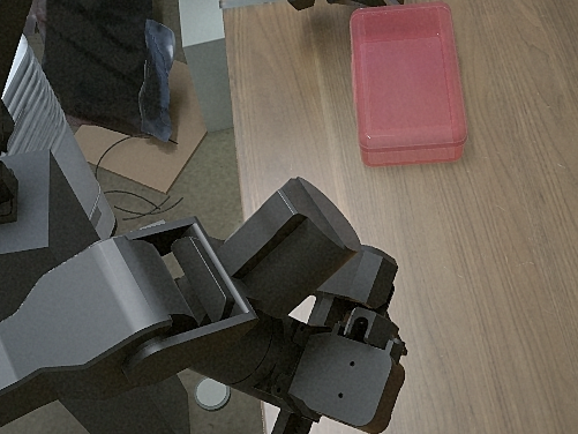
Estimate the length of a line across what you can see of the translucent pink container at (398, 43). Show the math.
Real size ≈ 12.3 cm
Opposite edges: (352, 89), (461, 80)
Size in the image = sqrt((461 - 352)^2 + (89 - 80)^2) = 109 px
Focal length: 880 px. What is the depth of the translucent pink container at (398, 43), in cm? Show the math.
Distance = focal length * real size / size in the image = 880 * 12.3 / 109 = 99.3 cm
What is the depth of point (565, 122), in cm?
102.2
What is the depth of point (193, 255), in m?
0.488
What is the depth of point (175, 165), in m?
2.117
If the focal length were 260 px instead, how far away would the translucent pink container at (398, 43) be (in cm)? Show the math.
Distance = focal length * real size / size in the image = 260 * 12.3 / 109 = 29.3 cm
